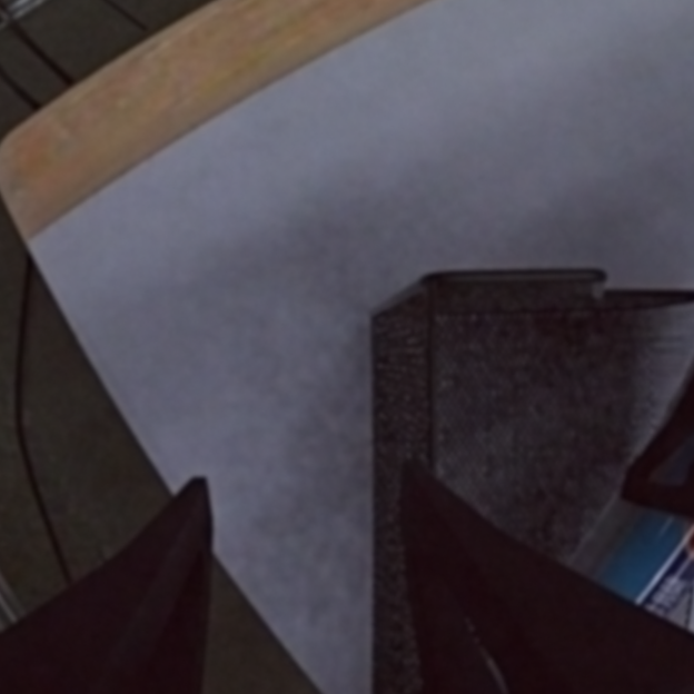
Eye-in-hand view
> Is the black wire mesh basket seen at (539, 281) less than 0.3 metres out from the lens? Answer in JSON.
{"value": true}
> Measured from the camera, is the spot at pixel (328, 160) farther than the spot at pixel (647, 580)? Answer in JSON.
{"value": true}
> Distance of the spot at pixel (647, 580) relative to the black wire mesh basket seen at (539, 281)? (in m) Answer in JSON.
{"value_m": 0.155}
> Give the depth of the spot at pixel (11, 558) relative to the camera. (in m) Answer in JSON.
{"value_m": 0.875}
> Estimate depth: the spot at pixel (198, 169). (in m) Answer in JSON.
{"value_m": 0.304}
